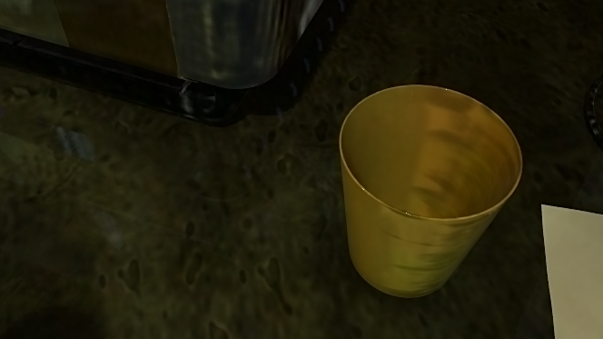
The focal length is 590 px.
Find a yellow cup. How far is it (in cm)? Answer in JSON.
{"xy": [451, 150], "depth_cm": 29.5}
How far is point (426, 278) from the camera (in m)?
0.276
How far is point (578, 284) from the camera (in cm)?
29.8
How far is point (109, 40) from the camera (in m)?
0.340
